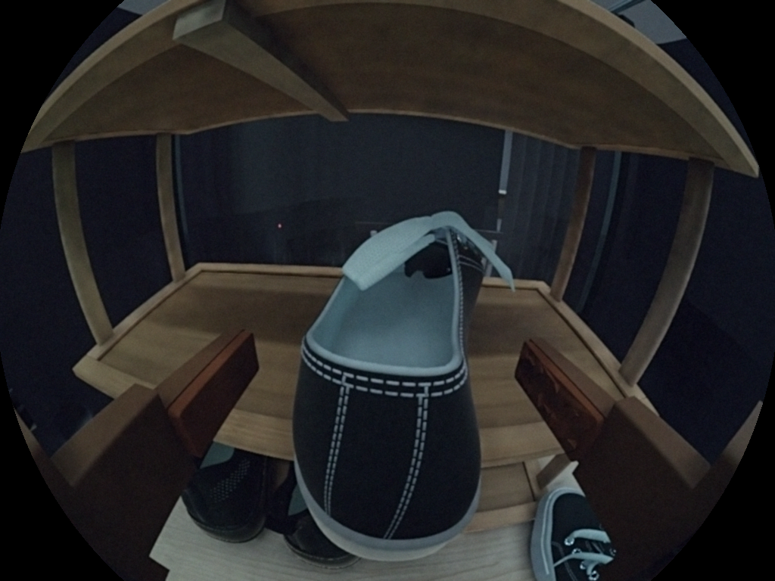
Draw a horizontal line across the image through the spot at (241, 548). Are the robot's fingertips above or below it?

Above.

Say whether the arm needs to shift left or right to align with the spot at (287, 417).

Left.

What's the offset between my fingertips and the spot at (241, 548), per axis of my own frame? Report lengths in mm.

144 mm to the left, then 250 mm down, then 12 mm forward.

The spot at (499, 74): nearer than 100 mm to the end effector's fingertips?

No.

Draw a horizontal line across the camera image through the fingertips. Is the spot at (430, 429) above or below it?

Below.

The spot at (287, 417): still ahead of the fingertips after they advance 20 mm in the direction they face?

Yes.

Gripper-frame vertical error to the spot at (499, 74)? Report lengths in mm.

110 mm up.

